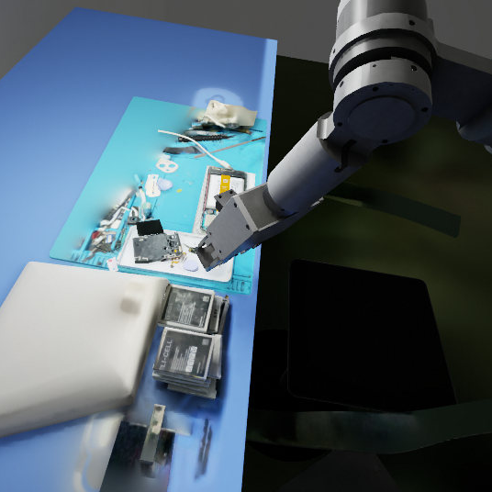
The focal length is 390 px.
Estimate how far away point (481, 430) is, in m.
0.590
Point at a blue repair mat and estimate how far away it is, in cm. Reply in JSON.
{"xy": [134, 140], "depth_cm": 76.0}
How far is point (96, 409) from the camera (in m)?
0.434
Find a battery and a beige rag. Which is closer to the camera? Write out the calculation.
Battery: pixel (175, 314), depth ≈ 47.4 cm
Beige rag: pixel (214, 113), depth ≈ 79.6 cm
Depths: 47.4 < 79.6
Closer: battery
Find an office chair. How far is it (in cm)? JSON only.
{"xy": [296, 379], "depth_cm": 78.3}
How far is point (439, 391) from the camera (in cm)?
79.7
